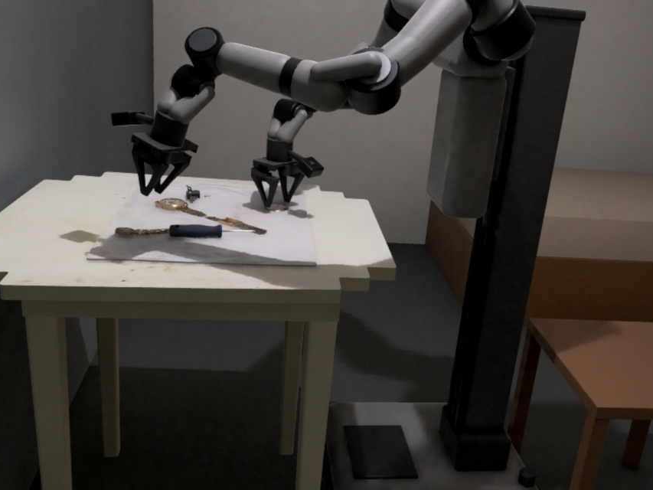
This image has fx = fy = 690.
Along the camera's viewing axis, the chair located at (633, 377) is 156 cm out.
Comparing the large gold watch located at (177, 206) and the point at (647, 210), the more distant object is the point at (647, 210).
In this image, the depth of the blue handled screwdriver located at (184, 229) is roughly 131 cm.
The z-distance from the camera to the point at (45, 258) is 119 cm.
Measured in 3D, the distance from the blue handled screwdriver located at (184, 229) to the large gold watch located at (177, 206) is 18 cm.
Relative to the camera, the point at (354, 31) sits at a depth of 329 cm.
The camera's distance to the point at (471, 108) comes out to 130 cm.
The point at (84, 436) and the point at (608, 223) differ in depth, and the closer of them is the point at (84, 436).
